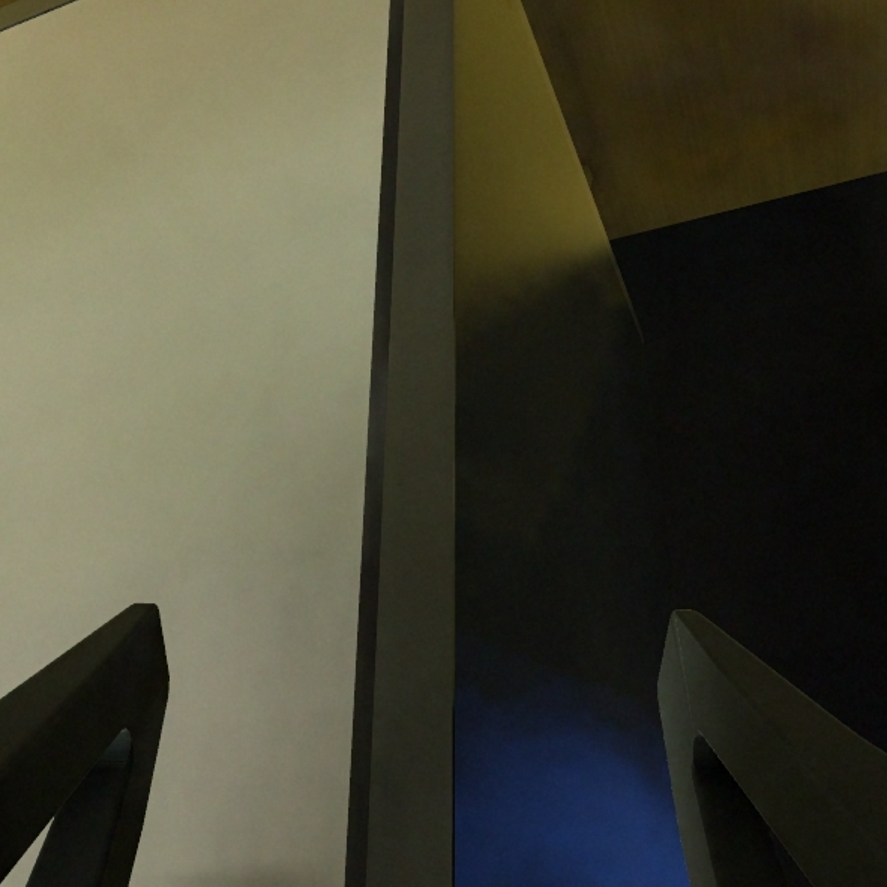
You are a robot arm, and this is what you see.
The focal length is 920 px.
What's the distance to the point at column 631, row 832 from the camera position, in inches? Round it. 11 inches
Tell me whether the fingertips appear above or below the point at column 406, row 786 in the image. Above
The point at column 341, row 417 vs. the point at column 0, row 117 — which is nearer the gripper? The point at column 341, row 417
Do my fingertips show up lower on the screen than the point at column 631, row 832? No
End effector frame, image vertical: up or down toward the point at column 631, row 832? Down
